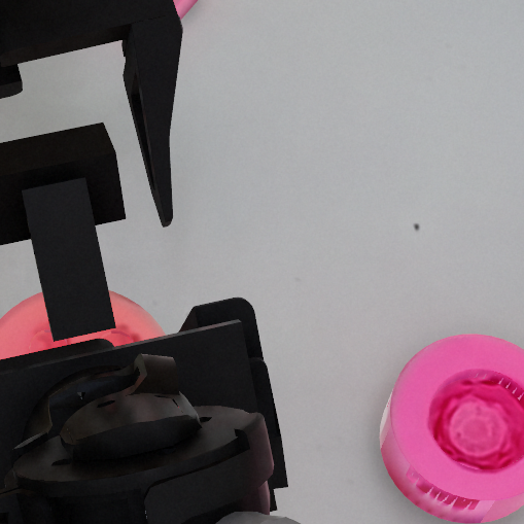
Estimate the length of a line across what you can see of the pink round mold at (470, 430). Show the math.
Real size: about 8.1 cm
Opposite edges: (430, 513), (514, 344)
Apparent size = sqrt((514 - 430)^2 + (513 - 344)^2) = 189 px
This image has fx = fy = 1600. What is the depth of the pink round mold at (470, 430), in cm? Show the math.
Depth = focal length * real size / apparent size = 1600 * 8.1 / 189 = 68.6 cm
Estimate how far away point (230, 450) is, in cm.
38.0
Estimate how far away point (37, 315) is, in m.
0.63
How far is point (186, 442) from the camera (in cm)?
38.7
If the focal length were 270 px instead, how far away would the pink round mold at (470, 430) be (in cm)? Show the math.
Depth = focal length * real size / apparent size = 270 * 8.1 / 189 = 11.6 cm
